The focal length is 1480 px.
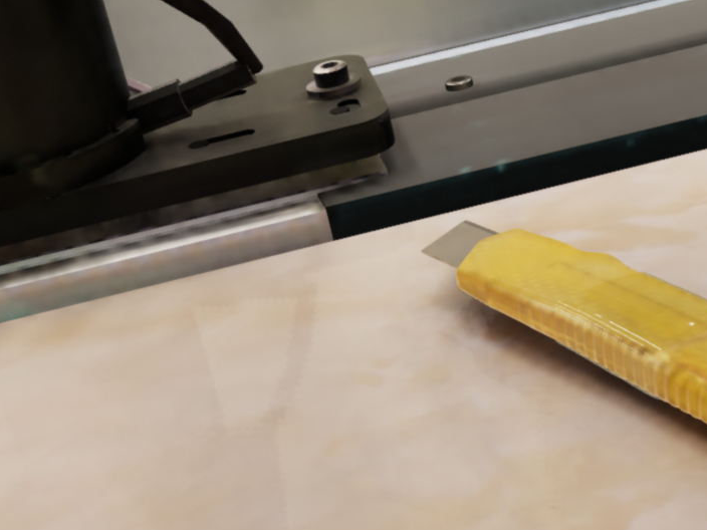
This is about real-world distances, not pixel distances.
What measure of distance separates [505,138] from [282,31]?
199 millimetres

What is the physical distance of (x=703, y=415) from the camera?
24.9 centimetres

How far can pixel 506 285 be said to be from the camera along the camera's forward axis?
0.298 metres

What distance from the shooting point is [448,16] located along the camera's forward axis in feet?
1.830

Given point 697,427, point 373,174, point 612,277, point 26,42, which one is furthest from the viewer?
point 373,174

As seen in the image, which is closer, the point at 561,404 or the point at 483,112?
the point at 561,404

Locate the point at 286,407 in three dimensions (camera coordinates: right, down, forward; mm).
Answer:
(-13, 29, 300)

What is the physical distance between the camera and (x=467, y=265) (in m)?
0.312

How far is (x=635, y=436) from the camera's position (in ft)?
0.853

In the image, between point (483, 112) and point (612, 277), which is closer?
point (612, 277)

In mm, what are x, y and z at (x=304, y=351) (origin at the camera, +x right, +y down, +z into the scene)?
(-11, 19, 321)

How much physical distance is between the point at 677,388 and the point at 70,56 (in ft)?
0.676

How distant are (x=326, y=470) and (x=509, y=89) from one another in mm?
210

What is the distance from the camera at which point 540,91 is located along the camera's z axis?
447 millimetres

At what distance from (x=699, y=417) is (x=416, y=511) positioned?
5.1 cm

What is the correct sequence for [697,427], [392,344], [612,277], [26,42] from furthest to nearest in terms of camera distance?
[26,42] > [392,344] > [612,277] > [697,427]

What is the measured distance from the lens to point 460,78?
466 mm

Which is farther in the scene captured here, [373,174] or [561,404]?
[373,174]

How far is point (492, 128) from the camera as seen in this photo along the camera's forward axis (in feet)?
1.392

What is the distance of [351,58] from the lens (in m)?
0.456

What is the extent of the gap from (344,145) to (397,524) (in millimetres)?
168

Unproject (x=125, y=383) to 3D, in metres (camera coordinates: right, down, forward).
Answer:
(-0.050, 0.026, 0.326)

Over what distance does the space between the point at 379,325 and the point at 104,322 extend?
0.074 m
